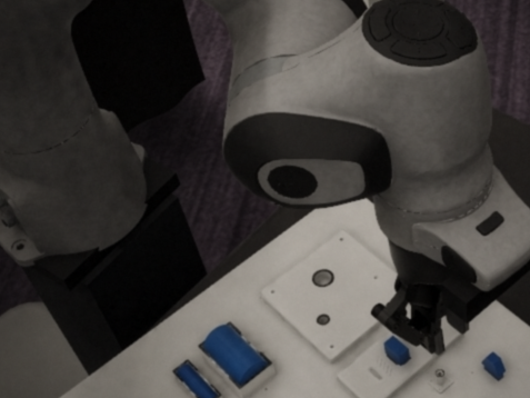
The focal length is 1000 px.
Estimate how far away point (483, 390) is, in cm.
90.8
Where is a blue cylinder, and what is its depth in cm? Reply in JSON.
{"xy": [196, 386], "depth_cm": 92.2}
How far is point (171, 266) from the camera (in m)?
1.15
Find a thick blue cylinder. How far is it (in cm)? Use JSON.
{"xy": [223, 338], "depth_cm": 93.0}
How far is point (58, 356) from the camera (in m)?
1.61
